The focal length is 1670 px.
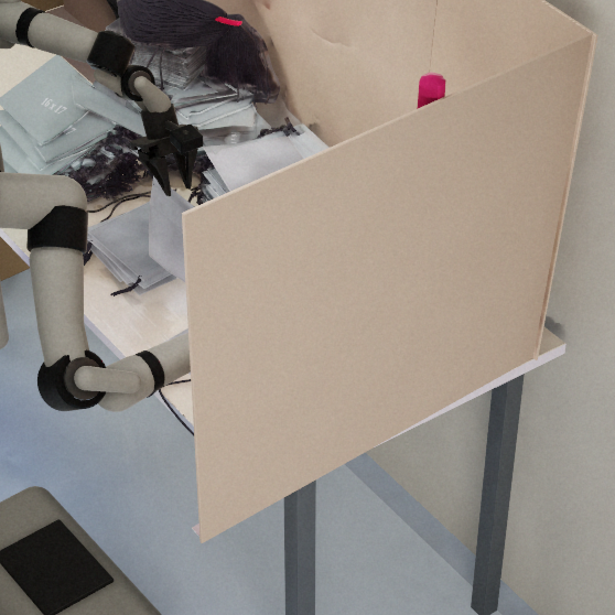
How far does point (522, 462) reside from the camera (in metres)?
3.206

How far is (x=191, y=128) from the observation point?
271.2 centimetres

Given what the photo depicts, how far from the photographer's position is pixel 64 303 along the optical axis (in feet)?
7.990

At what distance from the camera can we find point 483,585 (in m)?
3.315

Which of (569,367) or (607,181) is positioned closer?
(607,181)

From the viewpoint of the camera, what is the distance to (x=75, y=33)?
8.913ft

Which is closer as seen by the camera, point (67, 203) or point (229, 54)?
point (67, 203)

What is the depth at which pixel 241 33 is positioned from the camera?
10.494ft

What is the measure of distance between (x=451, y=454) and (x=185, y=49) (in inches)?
38.72

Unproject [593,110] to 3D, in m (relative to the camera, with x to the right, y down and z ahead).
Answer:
(0.449, -0.309, 2.631)

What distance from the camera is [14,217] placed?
242.4 cm

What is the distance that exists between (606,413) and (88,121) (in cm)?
110.6

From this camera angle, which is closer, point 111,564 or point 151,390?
point 151,390

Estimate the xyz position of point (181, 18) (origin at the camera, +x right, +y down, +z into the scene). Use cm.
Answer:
(-23.5, -53.8, 312.0)

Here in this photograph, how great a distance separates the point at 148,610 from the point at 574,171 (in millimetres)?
1157

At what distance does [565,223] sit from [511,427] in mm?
435

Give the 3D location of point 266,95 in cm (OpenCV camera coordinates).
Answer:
(-8.0, -40.9, 323.5)

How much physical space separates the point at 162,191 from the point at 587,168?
28.35 inches

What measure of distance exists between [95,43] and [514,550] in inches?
53.56

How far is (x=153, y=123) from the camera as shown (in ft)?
9.027

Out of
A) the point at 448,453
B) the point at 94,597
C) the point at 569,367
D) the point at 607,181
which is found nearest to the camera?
the point at 607,181

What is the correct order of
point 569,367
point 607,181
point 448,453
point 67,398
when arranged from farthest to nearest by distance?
1. point 448,453
2. point 569,367
3. point 607,181
4. point 67,398

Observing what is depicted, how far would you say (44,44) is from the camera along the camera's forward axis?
2.743 m
